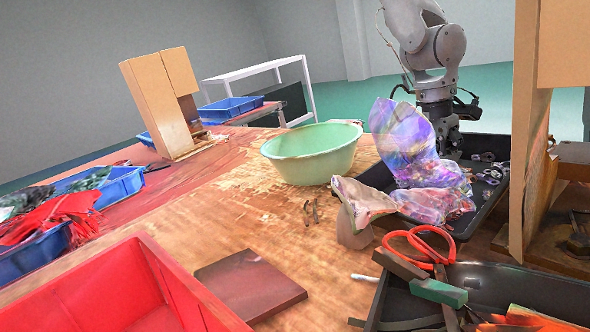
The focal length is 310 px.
[request] Pick the nearer of the red scissors at (417, 241) and the spot at pixel (426, 323).
[reply] The spot at pixel (426, 323)
[request] Quick one: depth of the pale green basin at (320, 150) (centimeters)? A rough figure will do.
[reply] 93 centimetres
[request] How much distance separates the camera from the spot at pixel (460, 54) (centimeters)? A rough figure will do.
[reply] 55 centimetres
[request] How far into the scene is the spot at pixel (461, 219), counting from the camera (centimeters)? A rough figure will do.
[reply] 52 centimetres
[request] What's the camera's distance to the spot at pixel (490, 293) (centimeters)? A rough figure will do.
[reply] 35 centimetres
[request] Report the depth value at the spot at pixel (456, 267). I need it in centimeters. A rough figure will do.
[reply] 37 centimetres
